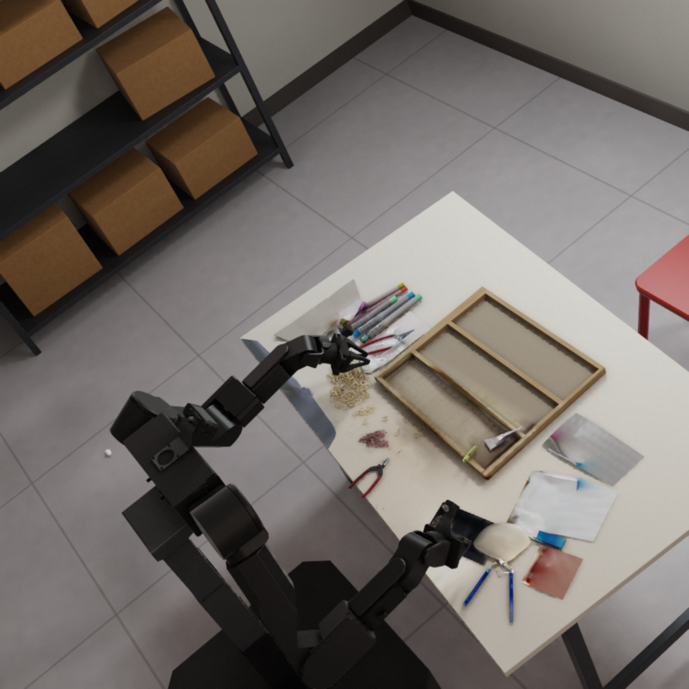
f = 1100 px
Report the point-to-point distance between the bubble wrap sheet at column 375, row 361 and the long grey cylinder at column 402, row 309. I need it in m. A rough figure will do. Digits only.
0.2

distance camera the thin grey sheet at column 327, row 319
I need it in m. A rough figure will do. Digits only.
3.2

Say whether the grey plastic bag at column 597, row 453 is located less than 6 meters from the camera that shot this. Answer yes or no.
yes

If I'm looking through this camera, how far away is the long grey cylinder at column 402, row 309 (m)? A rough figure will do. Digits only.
3.1

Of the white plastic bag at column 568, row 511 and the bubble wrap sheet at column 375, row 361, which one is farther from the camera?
bubble wrap sheet

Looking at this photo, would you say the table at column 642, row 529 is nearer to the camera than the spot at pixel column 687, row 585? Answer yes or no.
yes

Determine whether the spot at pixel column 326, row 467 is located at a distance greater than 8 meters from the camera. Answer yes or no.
no

